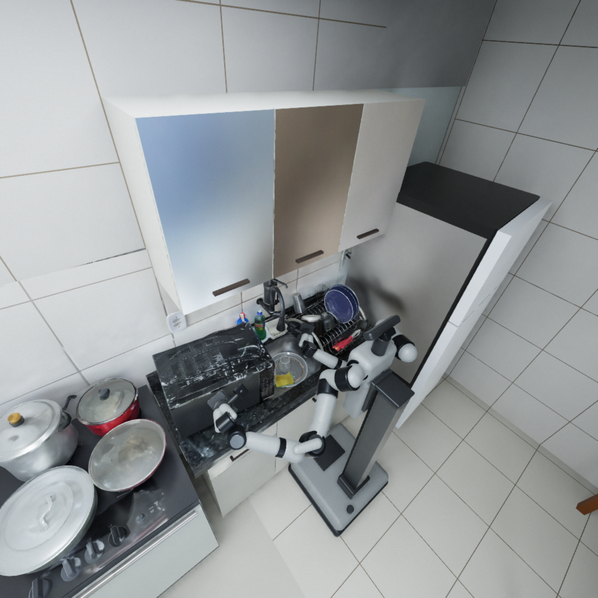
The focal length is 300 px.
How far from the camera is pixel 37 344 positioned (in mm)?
1123

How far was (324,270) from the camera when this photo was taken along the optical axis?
2037 millimetres

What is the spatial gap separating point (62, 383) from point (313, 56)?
1.672 metres

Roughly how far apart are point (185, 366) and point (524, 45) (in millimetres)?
2399

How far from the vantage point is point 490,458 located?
7.488ft

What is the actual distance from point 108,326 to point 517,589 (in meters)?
2.592

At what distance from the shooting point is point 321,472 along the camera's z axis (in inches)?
76.50

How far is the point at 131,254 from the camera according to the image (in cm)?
114.3

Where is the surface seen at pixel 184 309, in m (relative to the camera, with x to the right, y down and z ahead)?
(-0.409, 0.039, 1.092)

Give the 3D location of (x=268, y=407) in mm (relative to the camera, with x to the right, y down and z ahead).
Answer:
(-151, 543, 1527)

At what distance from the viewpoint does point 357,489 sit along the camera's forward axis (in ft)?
5.927

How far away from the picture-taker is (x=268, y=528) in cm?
187.0

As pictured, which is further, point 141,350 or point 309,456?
point 141,350

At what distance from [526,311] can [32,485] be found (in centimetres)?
278.7

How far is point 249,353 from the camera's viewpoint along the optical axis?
4.666 feet

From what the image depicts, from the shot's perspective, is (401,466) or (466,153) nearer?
(466,153)

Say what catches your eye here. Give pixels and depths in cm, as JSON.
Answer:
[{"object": "pressure cooker", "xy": [39, 445], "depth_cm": 105.7}, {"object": "large round pan", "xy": [62, 553], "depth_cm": 98.1}]

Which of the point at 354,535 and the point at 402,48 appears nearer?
the point at 402,48
